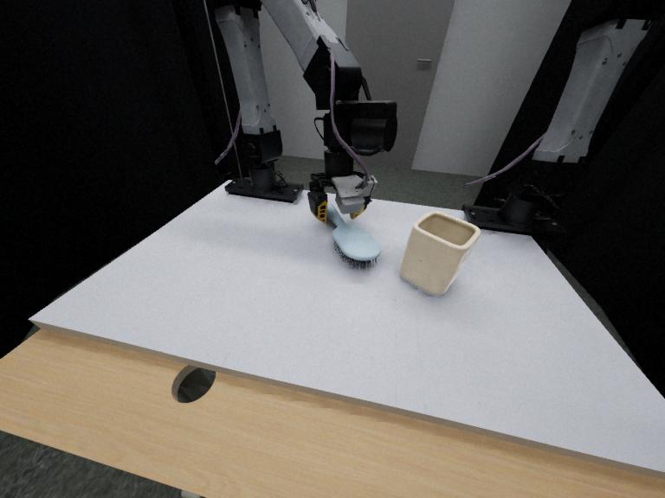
Estimate depth: point (x=202, y=412).
25.4 centimeters.
Which of the light blue hairbrush at pixel (x=364, y=247) and the beige square cup at pixel (x=448, y=253) is at the front, depth-wise?
The beige square cup.
Is the camera more than 20 centimeters away from point (x=580, y=328)? Yes or no?
Yes.
Which sits closer to the camera, point (x=455, y=366) or point (x=397, y=252), in this frame?
Point (x=455, y=366).
Depth of point (x=414, y=481) from the viewer?
21.9 centimeters.
depth of point (x=393, y=466)
22.6 centimeters.
Point (x=506, y=428) — depth?
23.8 centimeters.
